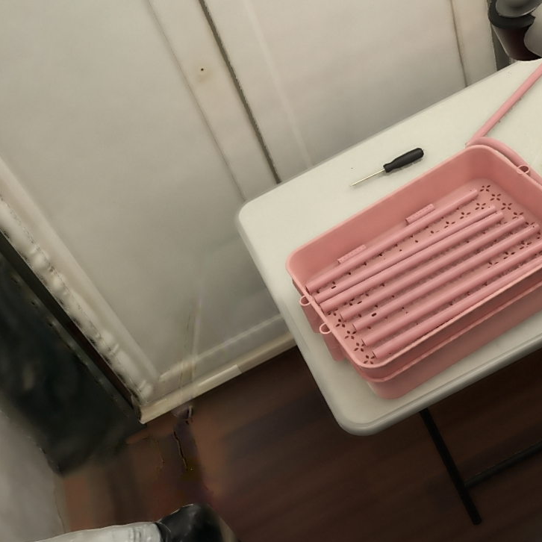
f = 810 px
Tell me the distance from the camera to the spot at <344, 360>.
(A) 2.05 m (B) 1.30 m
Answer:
(B) 1.30 m
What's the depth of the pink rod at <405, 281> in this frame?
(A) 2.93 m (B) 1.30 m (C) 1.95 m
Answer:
(B) 1.30 m
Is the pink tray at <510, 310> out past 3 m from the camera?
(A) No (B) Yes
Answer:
(A) No
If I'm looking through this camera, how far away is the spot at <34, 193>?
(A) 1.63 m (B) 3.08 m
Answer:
(A) 1.63 m
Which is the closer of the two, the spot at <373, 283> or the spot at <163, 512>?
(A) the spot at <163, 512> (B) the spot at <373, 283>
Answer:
(B) the spot at <373, 283>
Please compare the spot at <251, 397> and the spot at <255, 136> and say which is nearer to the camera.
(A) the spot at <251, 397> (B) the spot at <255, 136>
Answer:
(B) the spot at <255, 136>
